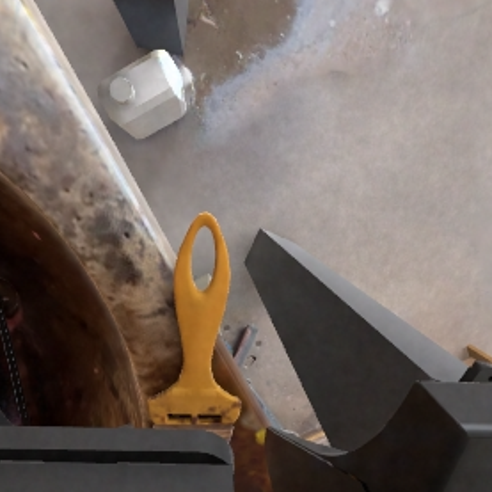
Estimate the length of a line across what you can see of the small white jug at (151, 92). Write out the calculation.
Real size ~ 19.5 cm
Endpoints: (109, 117), (180, 76)
Apparent size = sqrt((180 - 109)**2 + (117 - 76)**2) = 82 px
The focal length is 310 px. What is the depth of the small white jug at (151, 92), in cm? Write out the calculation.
Distance from the camera = focal length * real size / apparent size = 310 * 19.5 / 82 = 73.7 cm
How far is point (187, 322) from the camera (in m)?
0.22
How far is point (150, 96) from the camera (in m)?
0.72
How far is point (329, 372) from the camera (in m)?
0.41
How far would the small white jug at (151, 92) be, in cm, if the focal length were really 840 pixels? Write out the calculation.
Distance from the camera = focal length * real size / apparent size = 840 * 19.5 / 82 = 199.8 cm
